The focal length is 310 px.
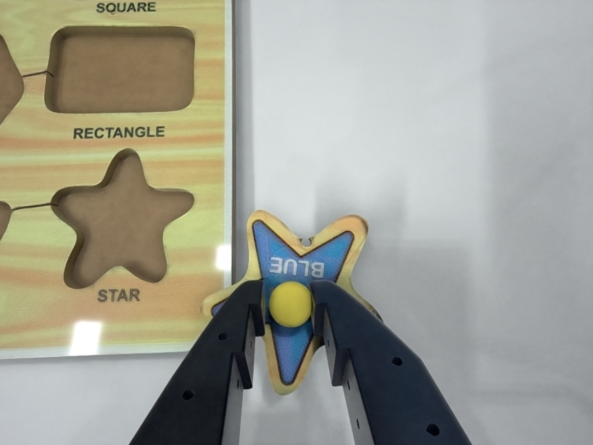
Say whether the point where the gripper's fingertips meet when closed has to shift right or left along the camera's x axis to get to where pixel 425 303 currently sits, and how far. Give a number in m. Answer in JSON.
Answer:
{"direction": "right", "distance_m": 0.032}

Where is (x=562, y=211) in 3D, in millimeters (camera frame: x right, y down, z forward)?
(94, -4, 109)

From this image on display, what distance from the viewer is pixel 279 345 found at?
71 millimetres

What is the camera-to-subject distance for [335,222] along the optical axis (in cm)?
7.6

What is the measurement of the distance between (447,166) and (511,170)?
0.076 ft

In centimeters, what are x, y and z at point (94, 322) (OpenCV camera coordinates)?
(-6.0, 2.9, 9.2)

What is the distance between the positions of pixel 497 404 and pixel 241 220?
4.03 inches

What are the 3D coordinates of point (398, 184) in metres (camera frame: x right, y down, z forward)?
(0.036, -0.013, 0.109)

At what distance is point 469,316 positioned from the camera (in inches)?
4.07

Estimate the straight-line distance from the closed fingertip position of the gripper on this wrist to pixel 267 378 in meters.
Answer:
0.05

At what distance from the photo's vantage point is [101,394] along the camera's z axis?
97mm

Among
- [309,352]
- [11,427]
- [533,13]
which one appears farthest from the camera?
[533,13]

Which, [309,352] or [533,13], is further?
[533,13]

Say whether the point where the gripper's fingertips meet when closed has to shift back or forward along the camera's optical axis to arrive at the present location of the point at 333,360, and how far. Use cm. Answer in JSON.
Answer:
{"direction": "back", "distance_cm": 1.6}

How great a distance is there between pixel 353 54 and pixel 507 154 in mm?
67

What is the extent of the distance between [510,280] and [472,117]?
59mm

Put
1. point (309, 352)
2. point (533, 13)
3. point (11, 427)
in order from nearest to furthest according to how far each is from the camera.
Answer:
1. point (309, 352)
2. point (11, 427)
3. point (533, 13)

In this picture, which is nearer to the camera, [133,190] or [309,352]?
[309,352]

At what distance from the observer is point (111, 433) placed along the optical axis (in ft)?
0.31

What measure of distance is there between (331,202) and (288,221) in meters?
0.02

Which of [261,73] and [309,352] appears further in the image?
[261,73]

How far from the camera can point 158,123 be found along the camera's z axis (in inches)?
4.00

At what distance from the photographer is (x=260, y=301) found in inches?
2.38

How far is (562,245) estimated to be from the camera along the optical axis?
108 mm

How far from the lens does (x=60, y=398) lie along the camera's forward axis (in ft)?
0.32

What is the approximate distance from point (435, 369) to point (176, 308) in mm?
84

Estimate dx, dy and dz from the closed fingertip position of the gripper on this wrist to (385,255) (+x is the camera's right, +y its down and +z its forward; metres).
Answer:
(0.020, -0.002, 0.034)
